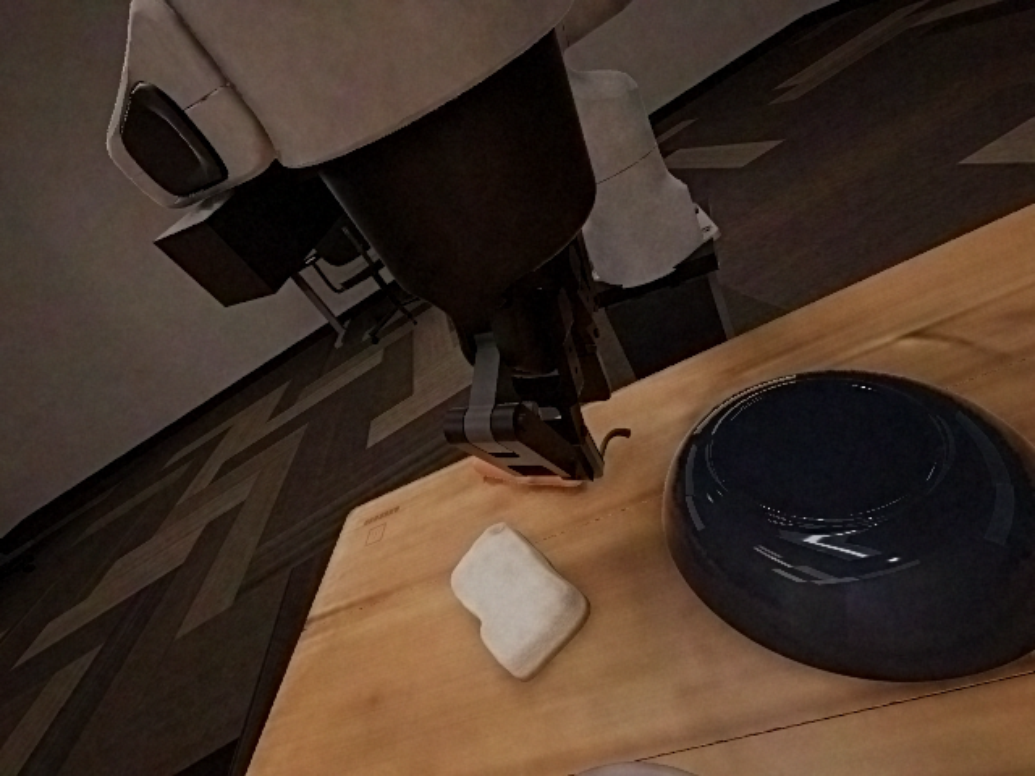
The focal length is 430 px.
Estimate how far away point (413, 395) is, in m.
2.094
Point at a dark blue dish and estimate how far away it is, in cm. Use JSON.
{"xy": [899, 468], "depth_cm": 21.0}
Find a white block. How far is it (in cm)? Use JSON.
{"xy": [524, 589], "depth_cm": 30.1}
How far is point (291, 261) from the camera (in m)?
0.137
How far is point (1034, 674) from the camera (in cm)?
17.8
